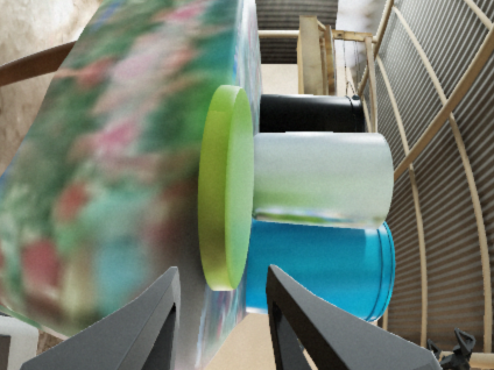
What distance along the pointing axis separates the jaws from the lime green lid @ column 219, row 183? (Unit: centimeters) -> 2.8 centimeters
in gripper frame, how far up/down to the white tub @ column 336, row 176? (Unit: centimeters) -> Down 3.0 centimeters
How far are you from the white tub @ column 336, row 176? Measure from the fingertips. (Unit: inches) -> 9.5 inches
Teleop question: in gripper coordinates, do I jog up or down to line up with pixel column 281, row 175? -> Down
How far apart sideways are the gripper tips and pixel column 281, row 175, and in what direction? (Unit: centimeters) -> Right 7.3 centimeters
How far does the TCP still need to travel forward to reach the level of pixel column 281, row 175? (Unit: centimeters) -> 21.2 centimeters
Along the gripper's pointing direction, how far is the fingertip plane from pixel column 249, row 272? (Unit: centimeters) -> 21.6 centimeters
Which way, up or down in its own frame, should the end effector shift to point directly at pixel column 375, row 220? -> Down
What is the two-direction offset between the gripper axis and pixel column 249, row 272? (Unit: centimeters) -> Right 4.4 centimeters and down 18.0 centimeters
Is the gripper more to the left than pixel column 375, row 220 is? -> Yes
